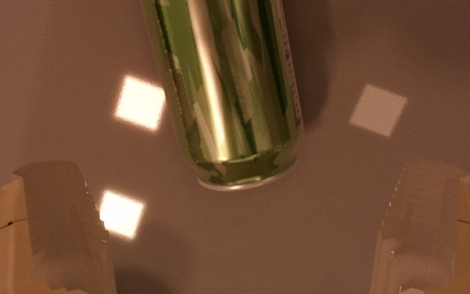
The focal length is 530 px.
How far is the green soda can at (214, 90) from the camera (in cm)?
25.5
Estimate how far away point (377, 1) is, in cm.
27.4
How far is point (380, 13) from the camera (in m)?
0.276
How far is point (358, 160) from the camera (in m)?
0.306
